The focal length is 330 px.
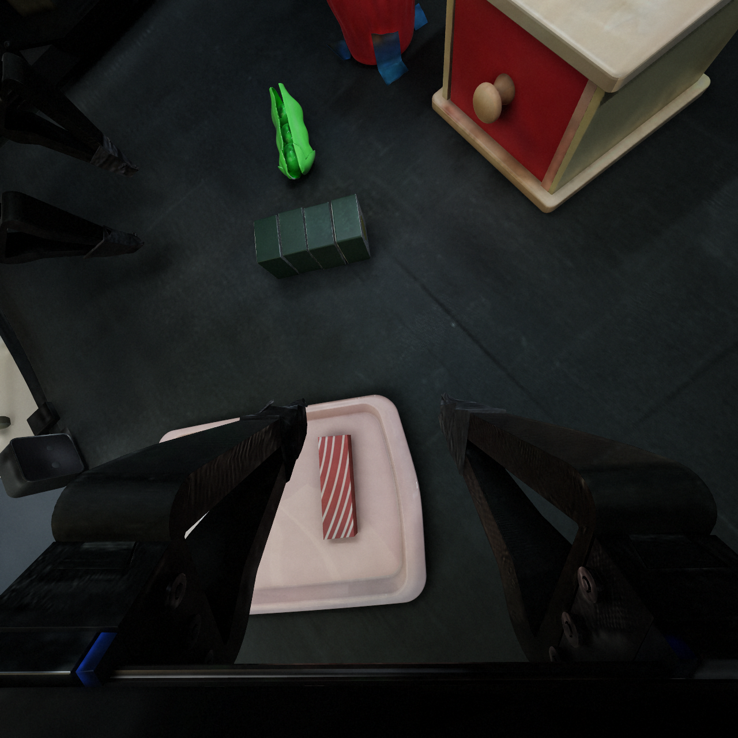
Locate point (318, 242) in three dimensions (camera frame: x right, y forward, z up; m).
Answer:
(-0.040, 0.257, 0.100)

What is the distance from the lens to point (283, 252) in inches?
10.35

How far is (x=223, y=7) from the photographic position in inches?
14.44

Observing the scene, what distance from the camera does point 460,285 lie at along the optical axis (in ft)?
0.881

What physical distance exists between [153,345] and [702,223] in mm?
473

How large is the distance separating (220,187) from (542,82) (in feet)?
0.950

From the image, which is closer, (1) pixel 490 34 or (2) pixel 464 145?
(1) pixel 490 34

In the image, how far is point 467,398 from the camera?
10.03 inches

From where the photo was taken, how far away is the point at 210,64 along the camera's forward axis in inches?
14.11

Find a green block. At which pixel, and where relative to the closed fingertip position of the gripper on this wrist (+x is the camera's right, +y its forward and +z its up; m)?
[269,255], offset (-0.082, 0.130, 0.107)

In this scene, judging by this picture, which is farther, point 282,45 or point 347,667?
point 282,45

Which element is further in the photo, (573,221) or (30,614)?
(573,221)

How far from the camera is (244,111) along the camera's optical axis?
340 mm

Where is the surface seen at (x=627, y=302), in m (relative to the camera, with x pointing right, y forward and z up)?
(0.192, 0.242, 0.049)

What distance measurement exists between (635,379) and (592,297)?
67 mm

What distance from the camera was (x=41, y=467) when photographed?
282 millimetres

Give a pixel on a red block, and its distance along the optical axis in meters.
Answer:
(337, 501), 0.249 meters

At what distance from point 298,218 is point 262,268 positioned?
68 millimetres

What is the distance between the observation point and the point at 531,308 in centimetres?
25.5
